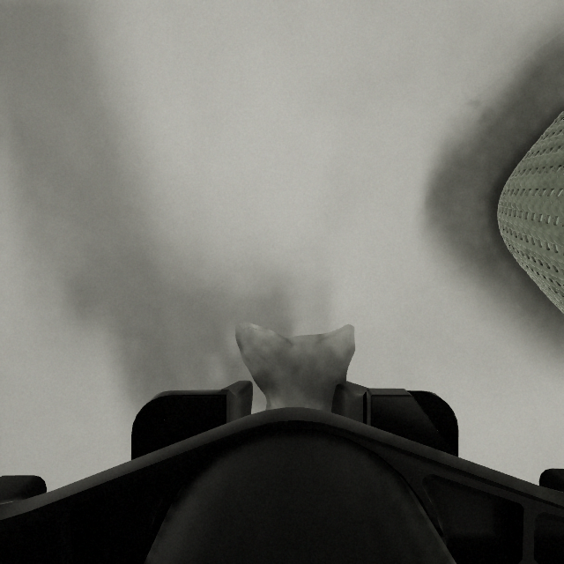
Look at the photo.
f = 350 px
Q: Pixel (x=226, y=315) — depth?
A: 20.9 centimeters
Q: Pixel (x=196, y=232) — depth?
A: 19.3 centimeters
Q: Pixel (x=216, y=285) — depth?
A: 20.3 centimeters
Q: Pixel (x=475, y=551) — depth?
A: 7.1 centimeters
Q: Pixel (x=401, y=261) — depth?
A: 20.6 centimeters
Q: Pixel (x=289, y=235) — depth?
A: 19.7 centimeters
